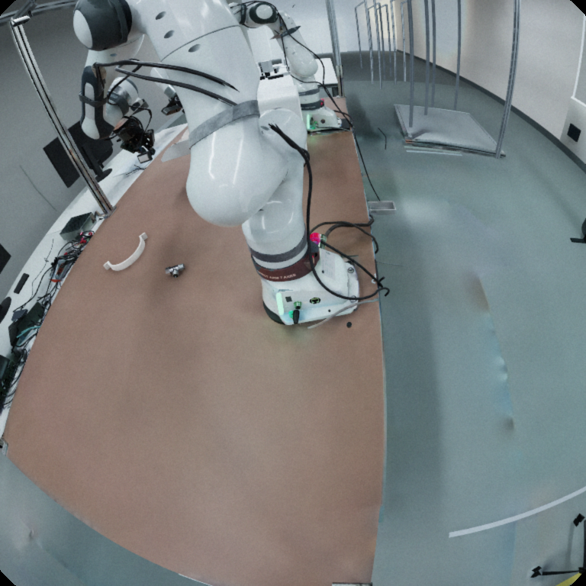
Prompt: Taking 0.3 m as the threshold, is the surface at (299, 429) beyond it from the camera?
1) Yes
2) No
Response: 1

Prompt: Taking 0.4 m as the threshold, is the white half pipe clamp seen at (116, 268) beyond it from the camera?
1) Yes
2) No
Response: 1

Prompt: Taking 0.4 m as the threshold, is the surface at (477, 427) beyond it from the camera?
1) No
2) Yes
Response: 2

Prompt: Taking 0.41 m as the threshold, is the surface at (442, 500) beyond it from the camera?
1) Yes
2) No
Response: 1

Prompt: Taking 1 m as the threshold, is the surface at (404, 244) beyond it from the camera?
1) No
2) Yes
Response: 2

